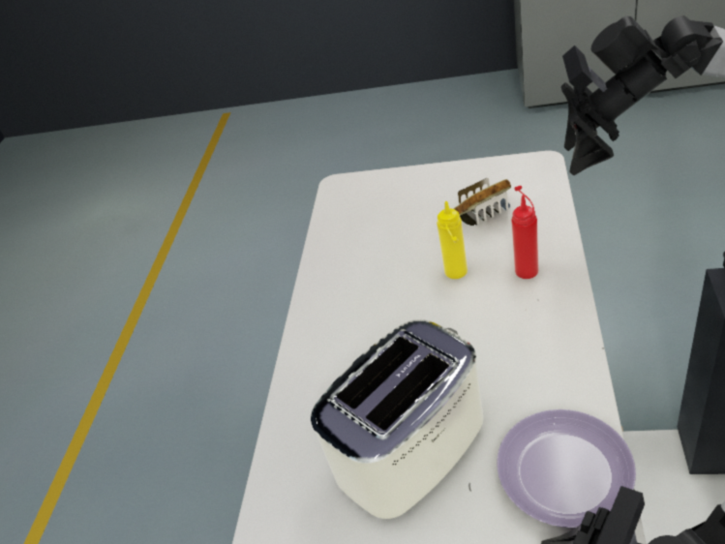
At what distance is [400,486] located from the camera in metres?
0.967

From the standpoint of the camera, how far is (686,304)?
6.909 feet

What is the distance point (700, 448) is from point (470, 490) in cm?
86.7

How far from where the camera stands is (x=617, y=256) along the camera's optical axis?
2314mm

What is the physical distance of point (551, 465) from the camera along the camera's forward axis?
1032mm

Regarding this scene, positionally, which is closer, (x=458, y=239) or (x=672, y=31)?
(x=672, y=31)

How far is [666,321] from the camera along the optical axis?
207.2 centimetres

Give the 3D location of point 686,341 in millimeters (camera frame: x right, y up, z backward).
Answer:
(954, -204, -2005)

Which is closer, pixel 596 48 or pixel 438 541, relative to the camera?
pixel 438 541

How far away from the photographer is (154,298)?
8.656ft

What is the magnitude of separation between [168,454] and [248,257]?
0.892m

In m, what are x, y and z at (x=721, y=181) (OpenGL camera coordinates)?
(1.314, 0.331, -2.492)

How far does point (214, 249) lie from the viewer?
9.178ft

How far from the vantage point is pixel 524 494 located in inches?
39.60

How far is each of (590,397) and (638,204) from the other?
1582mm

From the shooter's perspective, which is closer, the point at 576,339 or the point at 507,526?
the point at 507,526

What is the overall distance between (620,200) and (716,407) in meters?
1.175
